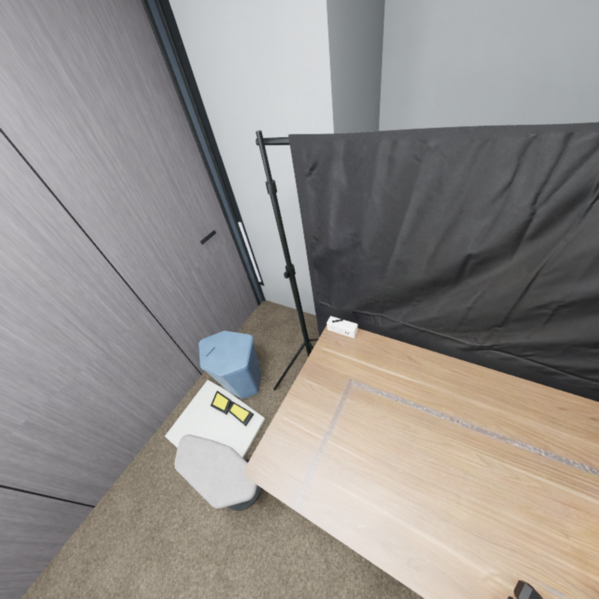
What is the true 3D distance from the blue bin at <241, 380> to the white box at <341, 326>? Estimated: 83.5 centimetres.
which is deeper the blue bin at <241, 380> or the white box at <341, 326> That's the blue bin.
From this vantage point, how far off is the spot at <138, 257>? About 143.5 centimetres from the camera.
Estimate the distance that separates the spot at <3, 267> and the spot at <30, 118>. Approximately 54.8 centimetres.
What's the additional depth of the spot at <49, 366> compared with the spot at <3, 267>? Around 20.4 centimetres deeper.
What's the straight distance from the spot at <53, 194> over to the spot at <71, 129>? About 26.6 centimetres.
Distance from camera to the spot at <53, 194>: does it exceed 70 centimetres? Yes
